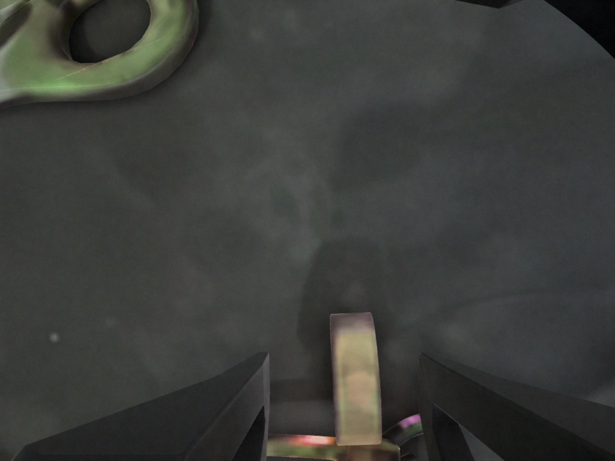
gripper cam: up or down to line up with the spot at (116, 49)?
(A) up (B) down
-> A
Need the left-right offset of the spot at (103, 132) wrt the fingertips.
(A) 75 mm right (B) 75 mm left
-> B
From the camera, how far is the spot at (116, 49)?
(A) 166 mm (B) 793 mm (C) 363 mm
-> A
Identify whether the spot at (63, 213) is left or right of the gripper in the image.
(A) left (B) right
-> A
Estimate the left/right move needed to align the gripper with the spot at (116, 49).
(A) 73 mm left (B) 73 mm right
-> A
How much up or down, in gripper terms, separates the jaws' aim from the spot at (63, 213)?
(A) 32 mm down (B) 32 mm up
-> B
